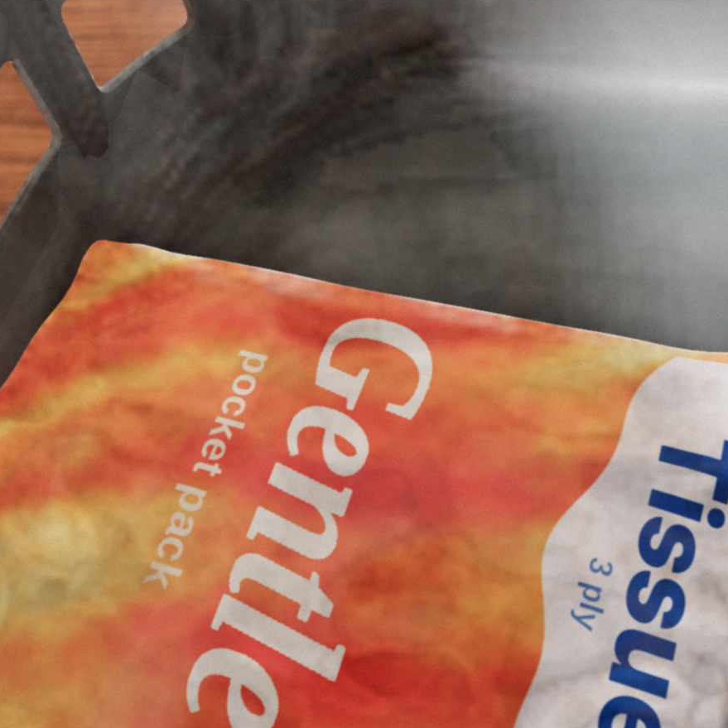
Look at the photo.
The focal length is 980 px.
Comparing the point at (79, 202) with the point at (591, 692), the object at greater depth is the point at (79, 202).
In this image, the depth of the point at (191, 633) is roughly 8 cm.
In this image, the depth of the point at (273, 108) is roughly 15 cm.
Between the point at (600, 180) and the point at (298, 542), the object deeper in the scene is the point at (600, 180).
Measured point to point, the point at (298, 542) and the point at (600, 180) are 8 cm apart.
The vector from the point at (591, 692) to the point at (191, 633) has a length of 3 cm.
